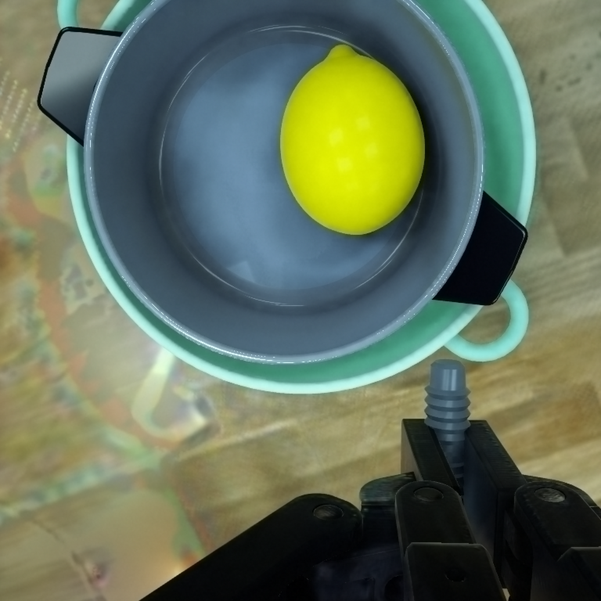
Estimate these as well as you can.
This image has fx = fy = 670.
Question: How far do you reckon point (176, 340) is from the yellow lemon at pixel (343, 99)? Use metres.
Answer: approx 0.099 m

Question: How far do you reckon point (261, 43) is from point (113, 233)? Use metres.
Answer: approx 0.095 m

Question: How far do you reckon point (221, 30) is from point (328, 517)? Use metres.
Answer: approx 0.193 m

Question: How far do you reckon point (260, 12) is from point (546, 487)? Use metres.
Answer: approx 0.191 m

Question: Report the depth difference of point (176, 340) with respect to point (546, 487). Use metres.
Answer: It's 0.112 m deeper.

